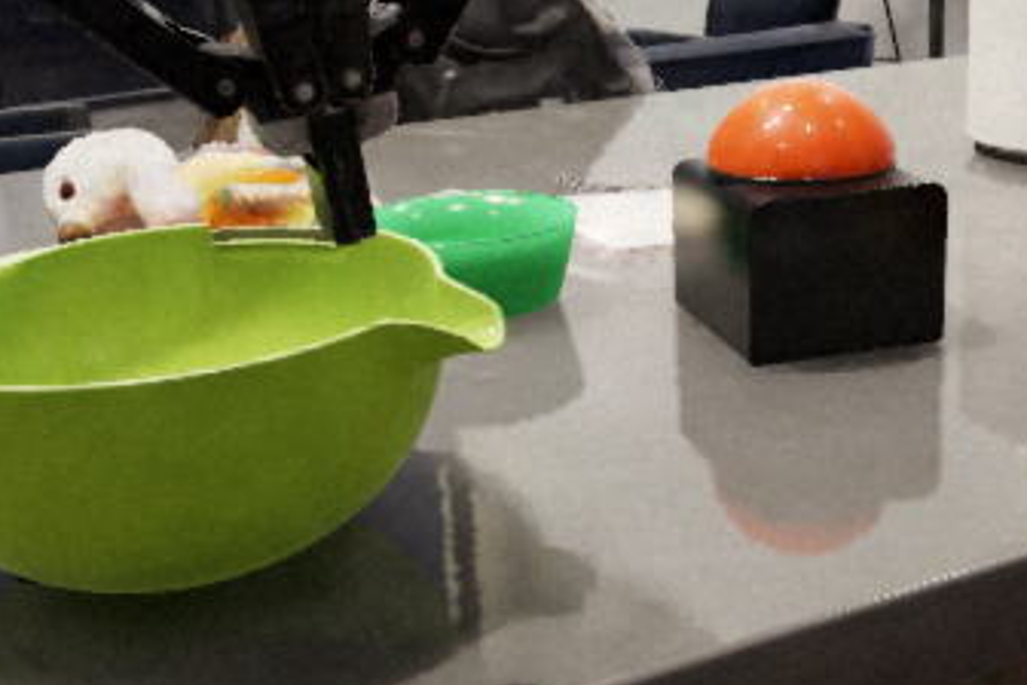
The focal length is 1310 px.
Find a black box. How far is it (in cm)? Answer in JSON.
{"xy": [860, 258], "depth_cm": 58.6}
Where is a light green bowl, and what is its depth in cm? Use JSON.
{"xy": [59, 454], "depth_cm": 35.1}
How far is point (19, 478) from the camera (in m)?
0.355
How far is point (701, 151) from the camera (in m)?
1.091
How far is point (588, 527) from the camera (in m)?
0.449
